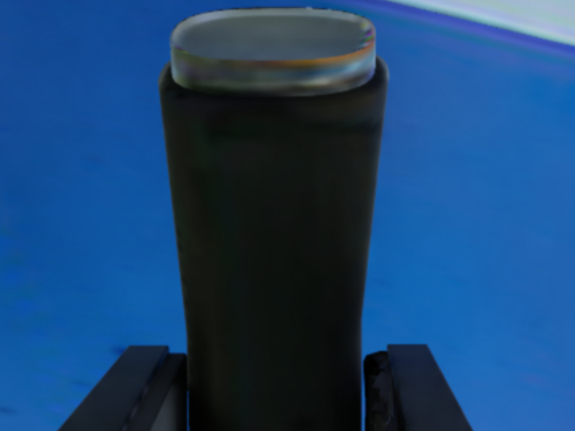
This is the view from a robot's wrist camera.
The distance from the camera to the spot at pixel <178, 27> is 183mm.
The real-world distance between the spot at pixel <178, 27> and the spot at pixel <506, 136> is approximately 96mm.
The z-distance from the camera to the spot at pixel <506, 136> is 256mm.
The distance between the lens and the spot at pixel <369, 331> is 272mm.
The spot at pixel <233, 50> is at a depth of 175mm.
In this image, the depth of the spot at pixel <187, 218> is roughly 174mm.
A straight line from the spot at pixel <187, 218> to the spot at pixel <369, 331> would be 106mm long.
